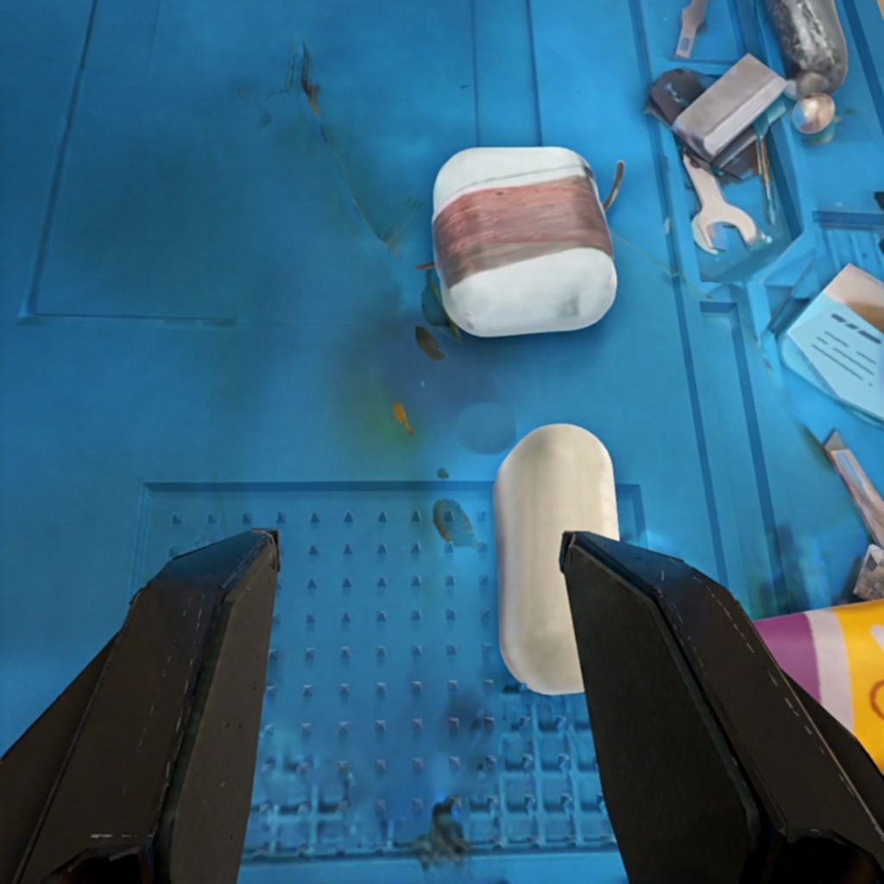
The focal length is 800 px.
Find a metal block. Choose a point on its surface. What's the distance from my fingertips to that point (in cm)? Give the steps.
Where the fingertips would meet: pixel (422, 545), depth ≈ 10.3 cm
Metal block: pixel (710, 117), depth ≈ 23.7 cm
Forward = object depth − fingertip depth = 23.7 − 10.3 = 13.4 cm
Right of the fingertips ≈ 8.2 cm
Down from the fingertips ≈ -10.9 cm
Total distance = √(forward² + right² + down²) = √(13.4² + 8.2² + (-10.9)²) = 19.1 cm
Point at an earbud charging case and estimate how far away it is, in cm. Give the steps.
Pixel: (498, 215)
Edges: (512, 334), (524, 147)
Apparent size = √((524 − 512)² + (334 − 147)²) = 187 px
Physical size ≈ 5.0 cm
Distance = focal length × physical size ÷ apparent size = 800 × 5.0 ÷ 187 = 21.4 cm
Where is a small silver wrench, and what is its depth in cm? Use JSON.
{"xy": [699, 172], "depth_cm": 23.9}
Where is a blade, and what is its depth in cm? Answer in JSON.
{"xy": [692, 17], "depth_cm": 26.4}
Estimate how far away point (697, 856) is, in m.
0.062
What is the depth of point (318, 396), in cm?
19.8
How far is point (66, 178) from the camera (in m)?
0.219
